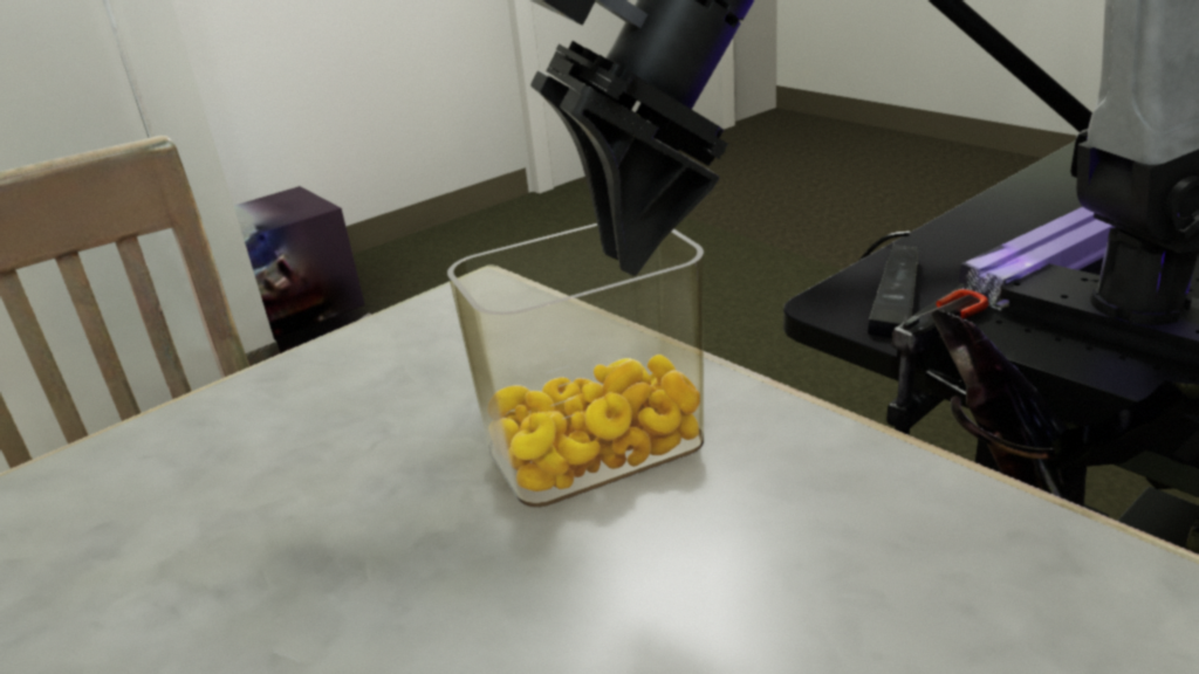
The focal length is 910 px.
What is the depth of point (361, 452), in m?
0.695
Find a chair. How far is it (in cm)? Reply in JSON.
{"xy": [110, 204], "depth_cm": 103.0}
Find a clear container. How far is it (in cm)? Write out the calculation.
Pixel: (577, 396)
Endpoints: (568, 230), (625, 477)
Size in the image = sqrt((625 - 568)^2 + (477 - 230)^2) = 253 px
Real size: about 17.8 cm
Distance = focal length * real size / size in the image = 910 * 17.8 / 253 = 64.0 cm
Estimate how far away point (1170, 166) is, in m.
0.631
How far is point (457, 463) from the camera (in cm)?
67.0
